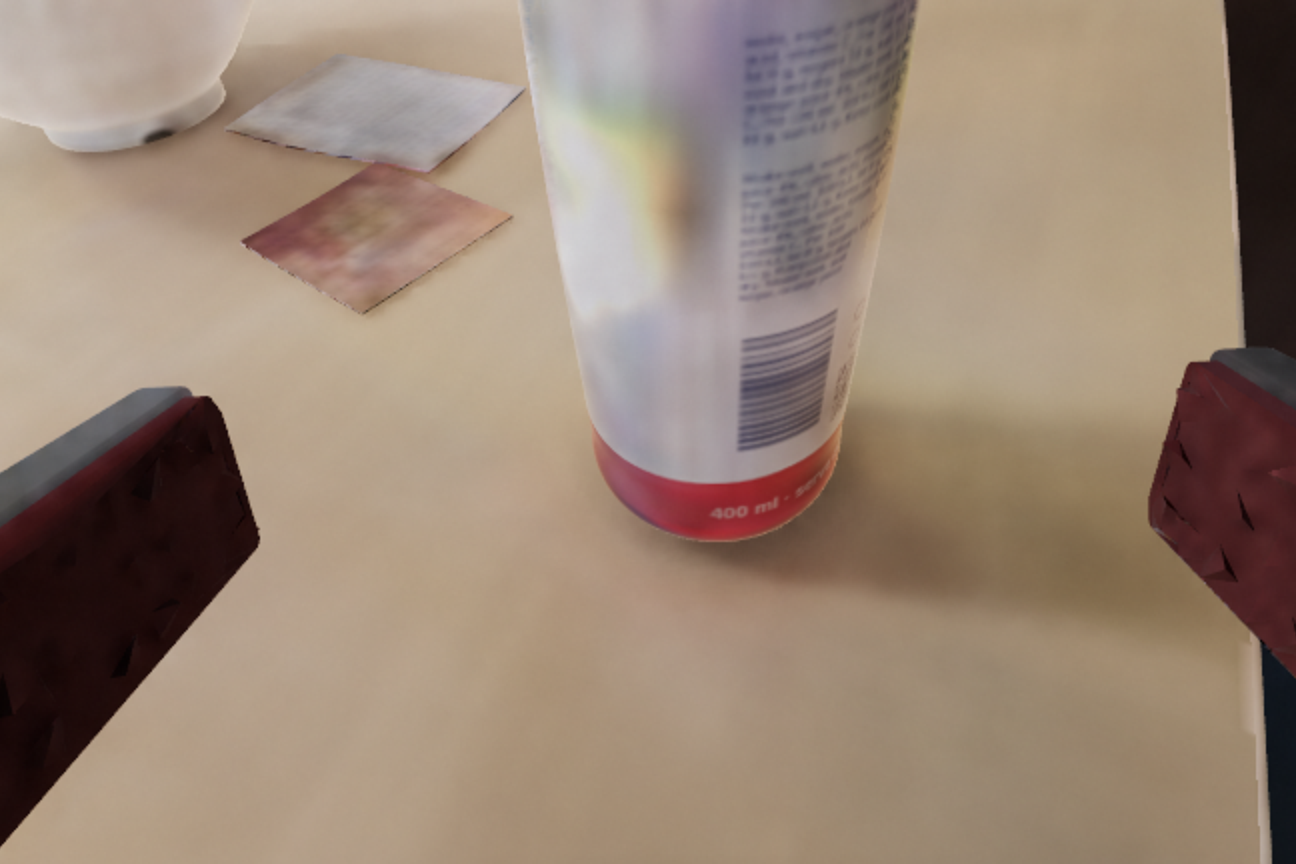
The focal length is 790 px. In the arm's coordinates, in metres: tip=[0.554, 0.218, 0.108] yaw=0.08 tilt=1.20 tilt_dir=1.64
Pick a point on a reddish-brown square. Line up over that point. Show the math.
Reddish-brown square: at (339, 231)
Where the gripper would land: (699, 815)
Offset right in the picture: about -0.131 m
Offset up in the picture: about 0.204 m
Picture right, in the arm's axes = (cos(yaw), sin(yaw)) = (cos(0.08), sin(0.08)) = (0.997, 0.080)
Picture up, in the arm's axes = (-sin(yaw), cos(yaw)) = (-0.080, 0.997)
Move = offset right * picture right + offset up * picture up = -0.131 * (0.997, 0.080) + 0.204 * (-0.080, 0.997) = (-0.147, 0.193) m
Target = tip + move = (0.554, 0.218) + (-0.147, 0.193) = (0.407, 0.411) m
Length of the move = sqrt((-0.147)^2 + 0.193^2) = 0.243 m
Lined up before moving (within 0.02 m)? 0.243 >= 0.02, so no
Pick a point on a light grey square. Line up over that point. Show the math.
Light grey square: at (365, 97)
Where the gripper would land: (699, 815)
Offset right in the picture: about -0.152 m
Offset up in the picture: about 0.314 m
Picture right, in the arm's axes = (cos(yaw), sin(yaw)) = (cos(0.08), sin(0.08)) = (0.997, 0.080)
Picture up, in the arm's axes = (-sin(yaw), cos(yaw)) = (-0.080, 0.997)
Move = offset right * picture right + offset up * picture up = -0.152 * (0.997, 0.080) + 0.314 * (-0.080, 0.997) = (-0.177, 0.301) m
Target = tip + move = (0.554, 0.218) + (-0.177, 0.301) = (0.377, 0.519) m
Length of the move = sqrt((-0.177)^2 + 0.301^2) = 0.349 m
Lined up before moving (within 0.02 m)? 0.349 >= 0.02, so no
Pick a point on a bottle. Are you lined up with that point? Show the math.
Bottle: at (773, 163)
Where the gripper would land: (699, 815)
Offset right in the picture: about 0.013 m
Offset up in the picture: about 0.056 m
Picture right, in the arm's axes = (cos(yaw), sin(yaw)) = (cos(0.08), sin(0.08)) = (0.997, 0.080)
Picture up, in the arm's axes = (-sin(yaw), cos(yaw)) = (-0.080, 0.997)
Move = offset right * picture right + offset up * picture up = 0.013 * (0.997, 0.080) + 0.056 * (-0.080, 0.997) = (0.008, 0.057) m
Target = tip + move = (0.554, 0.218) + (0.008, 0.057) = (0.562, 0.275) m
Length of the move = sqrt(0.008^2 + 0.057^2) = 0.058 m
Lined up (within 0.02 m)? 0.058 >= 0.02, so no
